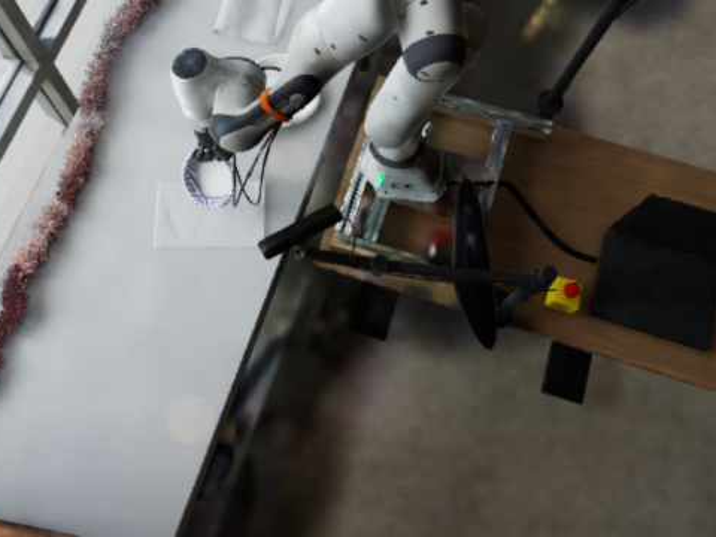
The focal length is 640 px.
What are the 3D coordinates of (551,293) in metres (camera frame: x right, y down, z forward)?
(0.484, 0.062, 1.655)

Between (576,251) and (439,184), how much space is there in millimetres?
397

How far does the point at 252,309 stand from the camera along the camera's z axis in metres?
1.562

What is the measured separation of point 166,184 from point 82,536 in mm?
857

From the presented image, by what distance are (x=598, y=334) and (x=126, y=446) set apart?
118.6 cm

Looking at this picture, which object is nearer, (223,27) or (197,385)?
(197,385)

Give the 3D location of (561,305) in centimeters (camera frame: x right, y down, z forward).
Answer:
(50.3, 9.1, 163.5)

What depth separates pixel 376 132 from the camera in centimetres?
132.9

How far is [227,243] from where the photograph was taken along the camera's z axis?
160.3cm

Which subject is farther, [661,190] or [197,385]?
[661,190]

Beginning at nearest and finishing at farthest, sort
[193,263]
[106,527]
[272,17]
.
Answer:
[106,527], [193,263], [272,17]

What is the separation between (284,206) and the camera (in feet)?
5.402

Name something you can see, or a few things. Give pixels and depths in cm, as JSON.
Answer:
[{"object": "emergency stop box", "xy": [564, 293], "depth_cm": 161.7}, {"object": "laptop", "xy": [674, 281], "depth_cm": 170.3}]

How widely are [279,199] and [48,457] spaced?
2.705 ft

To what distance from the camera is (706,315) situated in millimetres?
1681

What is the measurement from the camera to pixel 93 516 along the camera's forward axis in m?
1.395

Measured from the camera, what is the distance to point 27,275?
59.74 inches

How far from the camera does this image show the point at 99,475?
4.663 feet
